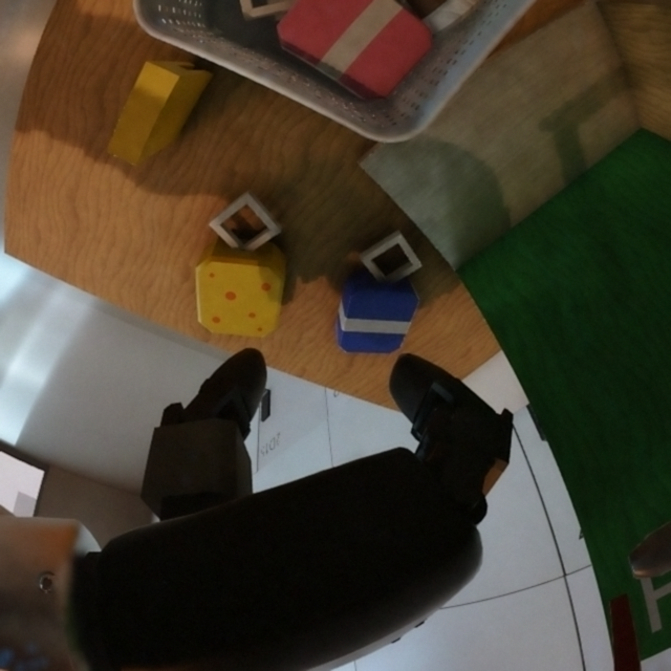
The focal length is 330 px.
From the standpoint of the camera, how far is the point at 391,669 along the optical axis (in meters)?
0.313

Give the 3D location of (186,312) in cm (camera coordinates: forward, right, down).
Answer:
(19.9, -9.7, -1.5)

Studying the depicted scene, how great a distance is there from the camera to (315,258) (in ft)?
0.596

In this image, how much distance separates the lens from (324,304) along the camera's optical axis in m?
0.206

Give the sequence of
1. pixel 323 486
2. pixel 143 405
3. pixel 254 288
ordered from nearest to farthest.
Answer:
1. pixel 323 486
2. pixel 254 288
3. pixel 143 405

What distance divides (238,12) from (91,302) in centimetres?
133.9

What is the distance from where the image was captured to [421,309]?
0.713 feet

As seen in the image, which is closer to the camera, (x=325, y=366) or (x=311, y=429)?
(x=325, y=366)

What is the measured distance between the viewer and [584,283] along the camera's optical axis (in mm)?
121

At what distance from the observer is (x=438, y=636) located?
298 mm

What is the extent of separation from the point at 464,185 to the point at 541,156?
0.166 ft

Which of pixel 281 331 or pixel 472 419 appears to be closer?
pixel 472 419

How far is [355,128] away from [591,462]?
5.45 inches

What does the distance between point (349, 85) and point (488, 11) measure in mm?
62

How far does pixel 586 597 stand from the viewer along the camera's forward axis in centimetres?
19.3

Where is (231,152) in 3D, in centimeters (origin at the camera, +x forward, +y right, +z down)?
(13.4, -4.9, -8.6)

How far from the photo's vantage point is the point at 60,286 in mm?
974
